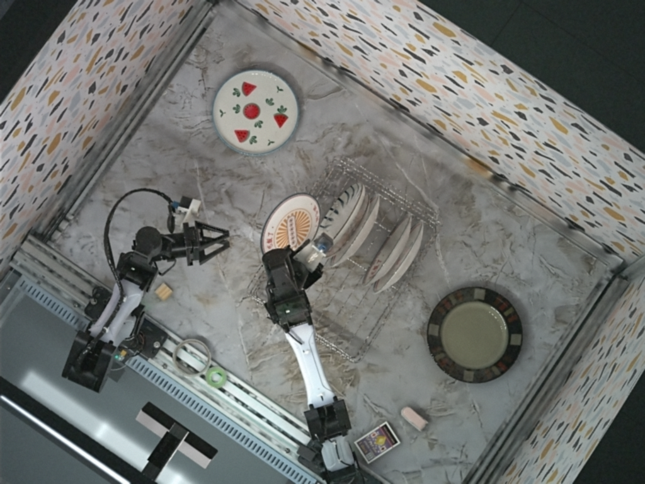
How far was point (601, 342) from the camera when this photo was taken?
15.019 ft

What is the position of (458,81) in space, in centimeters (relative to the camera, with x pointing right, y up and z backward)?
(29.0, 34.0, -421.7)

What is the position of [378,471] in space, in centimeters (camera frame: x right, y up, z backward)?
(13.1, -53.4, -463.0)

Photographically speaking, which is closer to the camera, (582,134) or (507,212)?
(582,134)

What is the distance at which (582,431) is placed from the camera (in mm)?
4097

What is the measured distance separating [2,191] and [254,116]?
2.376ft

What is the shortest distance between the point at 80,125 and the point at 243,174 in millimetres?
424

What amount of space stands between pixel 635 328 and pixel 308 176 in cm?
92.1

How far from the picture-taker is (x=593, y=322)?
4742 millimetres

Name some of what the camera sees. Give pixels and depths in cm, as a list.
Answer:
- purple card box (370,444): 462.2 cm
- pink mini stapler (420,425): 461.5 cm
- patterned watermelon plate (260,124): 472.6 cm
- white plate (383,260): 465.3 cm
- beige tape roll (181,345): 462.3 cm

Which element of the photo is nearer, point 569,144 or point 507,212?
point 569,144

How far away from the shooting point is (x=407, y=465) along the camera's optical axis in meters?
4.633

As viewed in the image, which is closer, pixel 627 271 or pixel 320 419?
pixel 320 419

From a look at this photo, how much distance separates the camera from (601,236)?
15.298 feet

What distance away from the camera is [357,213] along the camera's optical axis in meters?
4.632

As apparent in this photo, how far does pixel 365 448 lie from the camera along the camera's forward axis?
181.91 inches

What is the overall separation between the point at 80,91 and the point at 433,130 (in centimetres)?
89.7

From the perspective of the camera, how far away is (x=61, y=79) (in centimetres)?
414.8
